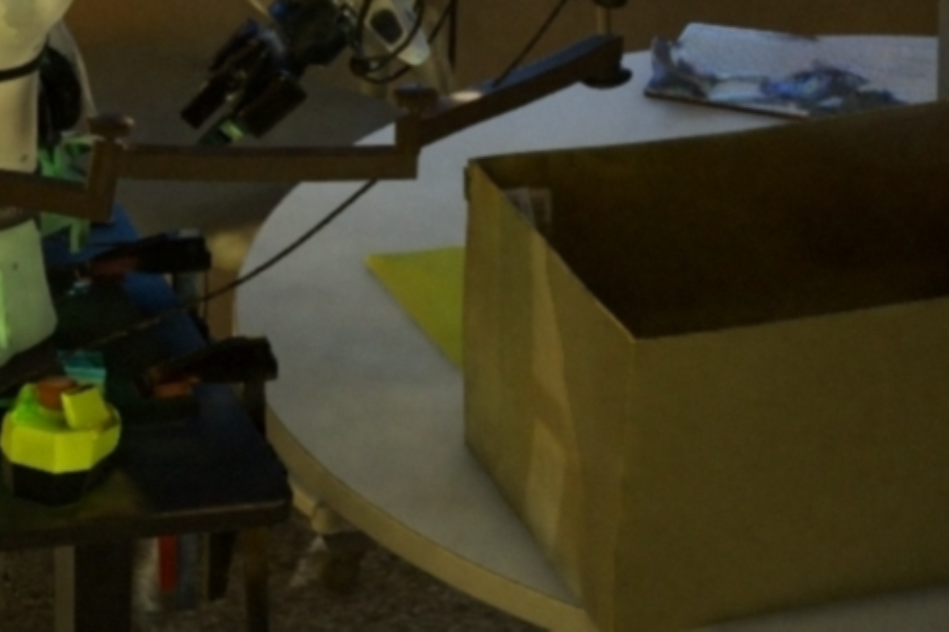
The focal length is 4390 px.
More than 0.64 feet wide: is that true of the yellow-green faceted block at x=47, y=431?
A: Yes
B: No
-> B
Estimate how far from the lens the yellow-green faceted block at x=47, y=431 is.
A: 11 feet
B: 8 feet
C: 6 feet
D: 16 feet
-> A
